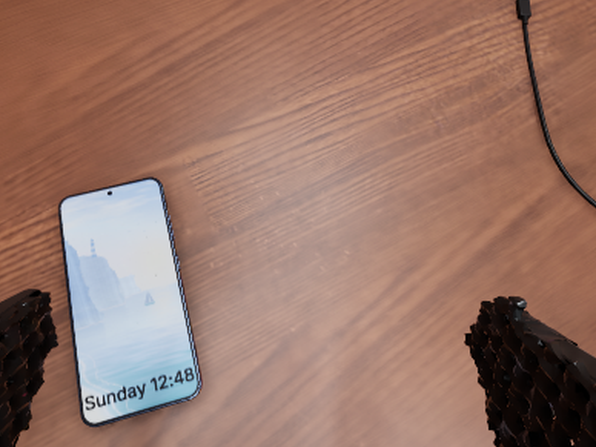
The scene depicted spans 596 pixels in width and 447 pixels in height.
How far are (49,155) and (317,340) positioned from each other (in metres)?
0.245

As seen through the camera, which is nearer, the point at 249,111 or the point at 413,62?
the point at 249,111

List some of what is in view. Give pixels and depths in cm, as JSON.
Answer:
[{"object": "phone", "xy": [128, 284], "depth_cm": 28.6}]

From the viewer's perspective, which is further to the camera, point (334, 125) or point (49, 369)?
point (334, 125)

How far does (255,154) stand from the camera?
0.337 metres

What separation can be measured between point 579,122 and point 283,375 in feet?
1.069

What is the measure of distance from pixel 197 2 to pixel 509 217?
1.066 ft

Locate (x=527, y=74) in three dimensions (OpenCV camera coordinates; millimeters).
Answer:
(204, -133, 388)

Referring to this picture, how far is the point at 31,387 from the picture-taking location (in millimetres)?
89

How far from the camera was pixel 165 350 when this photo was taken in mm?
275

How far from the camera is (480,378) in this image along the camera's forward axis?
4.02 inches

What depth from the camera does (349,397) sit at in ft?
0.938

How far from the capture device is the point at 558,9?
0.417 m

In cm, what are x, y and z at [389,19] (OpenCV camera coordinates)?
(8.4, -18.8, 39.5)

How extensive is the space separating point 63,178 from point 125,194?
0.175ft

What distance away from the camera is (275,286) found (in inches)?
12.00

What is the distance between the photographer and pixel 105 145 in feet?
1.074

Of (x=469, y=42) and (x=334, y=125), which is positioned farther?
(x=469, y=42)
